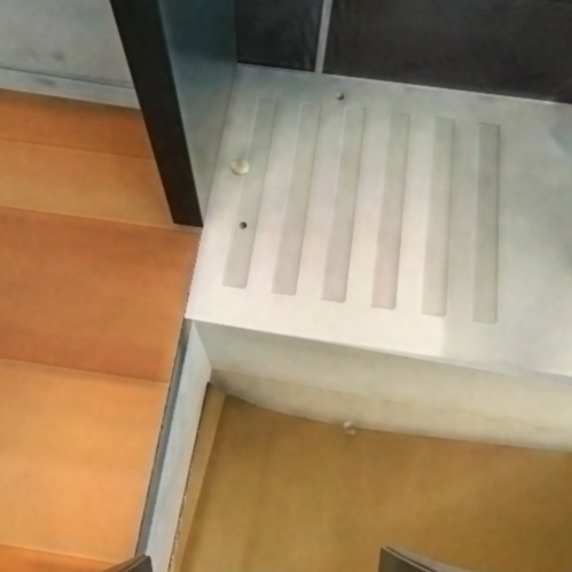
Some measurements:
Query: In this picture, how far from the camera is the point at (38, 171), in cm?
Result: 22.5cm
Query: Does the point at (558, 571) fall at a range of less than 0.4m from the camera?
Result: yes
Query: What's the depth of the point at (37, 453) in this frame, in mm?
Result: 184mm
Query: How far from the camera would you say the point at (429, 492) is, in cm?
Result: 26.3cm
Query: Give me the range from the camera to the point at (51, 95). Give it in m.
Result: 0.238m
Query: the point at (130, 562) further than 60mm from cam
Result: yes
